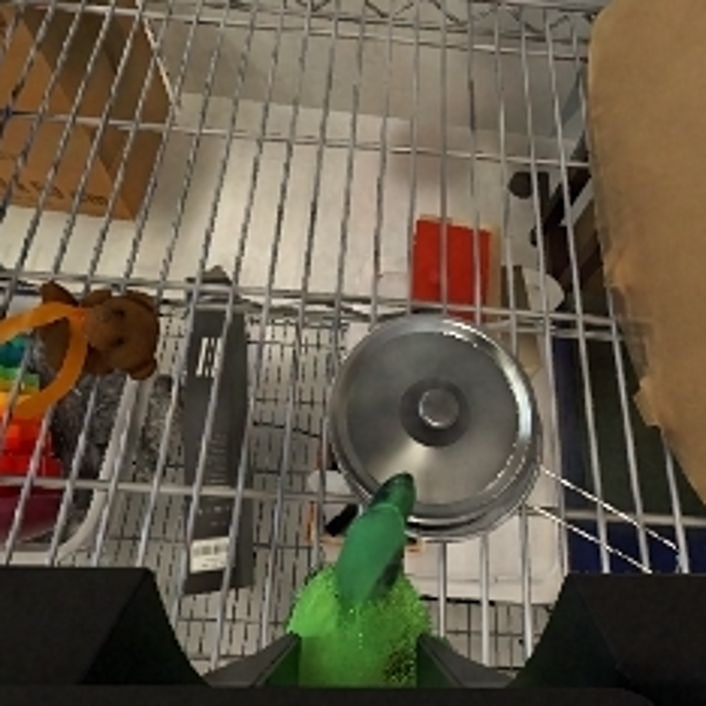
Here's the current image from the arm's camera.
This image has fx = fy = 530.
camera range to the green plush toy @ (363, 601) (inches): 5.1
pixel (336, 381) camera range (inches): 9.7
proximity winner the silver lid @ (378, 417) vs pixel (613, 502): silver lid @ (378, 417)
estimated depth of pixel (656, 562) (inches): 24.0
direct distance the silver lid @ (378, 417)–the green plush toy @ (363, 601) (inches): 4.7
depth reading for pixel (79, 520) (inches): 30.8
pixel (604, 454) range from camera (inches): 25.4
